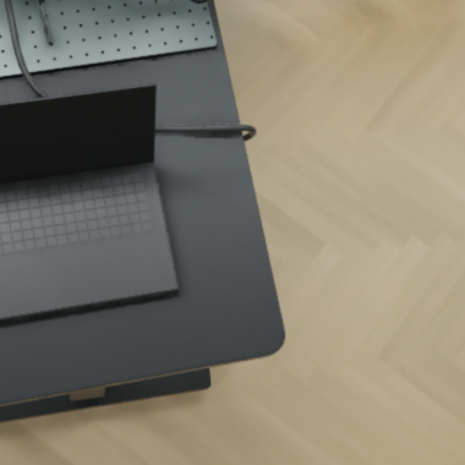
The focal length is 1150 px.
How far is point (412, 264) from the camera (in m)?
2.947
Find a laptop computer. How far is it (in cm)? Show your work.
Location: (48, 176)
Edges: (47, 96), (76, 309)
Span in pixels = √((76 − 47)² + (309 − 96)²) = 215 px
True span ≈ 38.0 cm
Depth = focal length × true span ÷ span in pixels = 1150 × 38.0 ÷ 215 = 203.3 cm
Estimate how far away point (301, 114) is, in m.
3.024
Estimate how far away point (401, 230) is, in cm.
297.1
